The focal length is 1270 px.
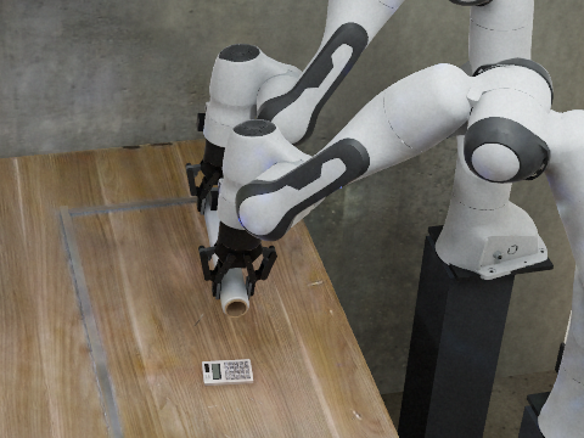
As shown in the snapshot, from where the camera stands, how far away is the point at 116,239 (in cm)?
251.7

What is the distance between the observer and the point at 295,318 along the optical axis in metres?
2.35

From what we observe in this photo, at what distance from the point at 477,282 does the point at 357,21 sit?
64.6 centimetres

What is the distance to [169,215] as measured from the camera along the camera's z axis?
101.92 inches

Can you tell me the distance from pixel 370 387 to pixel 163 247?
541 mm

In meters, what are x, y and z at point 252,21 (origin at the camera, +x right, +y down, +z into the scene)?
(-0.084, -0.420, 2.696)

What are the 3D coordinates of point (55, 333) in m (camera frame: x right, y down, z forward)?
(-0.425, 0.207, 2.282)

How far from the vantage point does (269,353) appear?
7.447ft

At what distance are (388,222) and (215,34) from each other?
69.9 cm

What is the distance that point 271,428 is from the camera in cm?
212.0

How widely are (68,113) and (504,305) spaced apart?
1.00 metres

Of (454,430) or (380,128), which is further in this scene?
(454,430)

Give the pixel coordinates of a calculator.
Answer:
[229, 376]

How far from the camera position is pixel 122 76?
2695mm

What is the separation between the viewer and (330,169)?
6.186ft

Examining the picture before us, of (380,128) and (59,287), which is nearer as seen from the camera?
(380,128)

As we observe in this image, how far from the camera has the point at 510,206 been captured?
248.3cm

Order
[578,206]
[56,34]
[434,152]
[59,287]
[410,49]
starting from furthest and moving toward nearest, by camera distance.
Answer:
[434,152] → [410,49] → [56,34] → [59,287] → [578,206]
